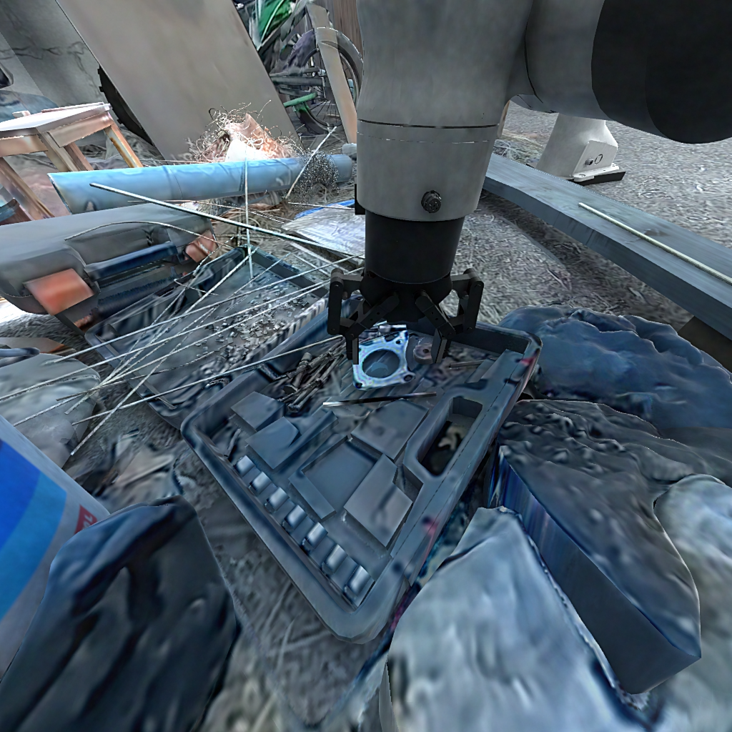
### closer one? the small wooden stool at 86,120 / the dark angular block at 560,467
The dark angular block is in front.

### Find out if the blue-grey plank at 676,284 is farther than 87 cm from the camera
No.

### Which is more close to camera, the spot at 720,660 or the metal gasket at 379,344?
The nearer one is the spot at 720,660.

### How far away from the viewer does the spot at 231,478 sit? A rough figure will do.
Approximately 26 cm.

